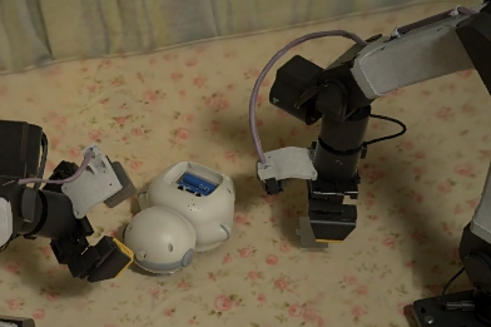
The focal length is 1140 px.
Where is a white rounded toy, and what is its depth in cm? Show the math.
Pixel: (201, 227)
Endpoints: (155, 179), (203, 251)
Size in the image = sqrt((203 - 155)**2 + (251 - 179)**2) = 87 px
True size ~ 11.9 cm
Depth = focal length * true size / size in the image = 1140 * 11.9 / 87 = 155.9 cm
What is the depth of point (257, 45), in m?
1.851
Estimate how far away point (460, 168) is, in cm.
162.8
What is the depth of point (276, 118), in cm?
173.3
